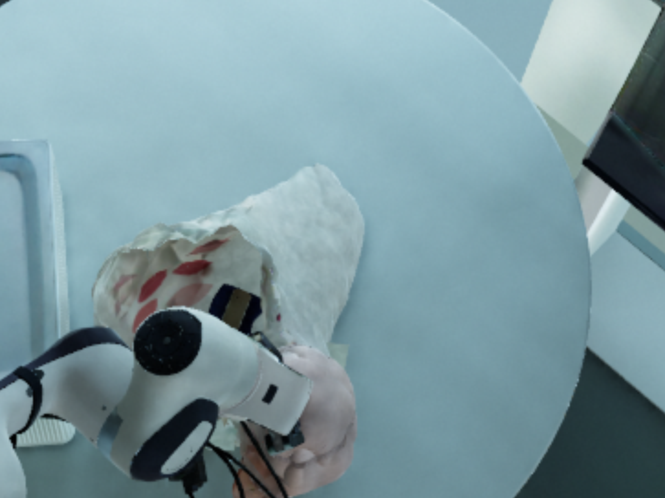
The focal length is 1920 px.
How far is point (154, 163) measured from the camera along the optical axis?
8.695ft

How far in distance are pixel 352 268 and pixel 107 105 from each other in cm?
42.1

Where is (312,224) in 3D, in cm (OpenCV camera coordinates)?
(-2.6, -3.2, 248.5)

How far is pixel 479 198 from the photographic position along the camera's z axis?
267.6 centimetres

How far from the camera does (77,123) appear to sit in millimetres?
2663

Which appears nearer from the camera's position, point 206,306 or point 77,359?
point 77,359

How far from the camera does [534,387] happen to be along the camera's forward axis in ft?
8.460

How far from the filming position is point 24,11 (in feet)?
8.927

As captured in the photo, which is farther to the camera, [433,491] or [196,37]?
[196,37]

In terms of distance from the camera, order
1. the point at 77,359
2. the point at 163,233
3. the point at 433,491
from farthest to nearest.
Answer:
the point at 433,491 → the point at 163,233 → the point at 77,359

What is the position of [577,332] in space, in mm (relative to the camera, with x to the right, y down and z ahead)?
(330, 112, 2615)

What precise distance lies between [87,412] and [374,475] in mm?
704

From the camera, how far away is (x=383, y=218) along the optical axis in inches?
104.37

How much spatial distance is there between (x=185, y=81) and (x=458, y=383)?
57.4cm

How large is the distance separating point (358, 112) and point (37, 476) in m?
0.686

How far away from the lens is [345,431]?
7.163 ft

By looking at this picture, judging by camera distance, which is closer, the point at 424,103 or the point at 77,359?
the point at 77,359

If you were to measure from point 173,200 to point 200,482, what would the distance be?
0.723 meters

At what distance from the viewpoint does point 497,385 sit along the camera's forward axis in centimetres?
257.5

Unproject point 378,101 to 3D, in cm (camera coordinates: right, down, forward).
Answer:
(6.4, -20.7, 271.8)

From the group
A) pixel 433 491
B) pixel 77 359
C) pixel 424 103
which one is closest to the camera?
pixel 77 359

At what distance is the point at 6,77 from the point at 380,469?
76.0 cm

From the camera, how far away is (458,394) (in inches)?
100.97
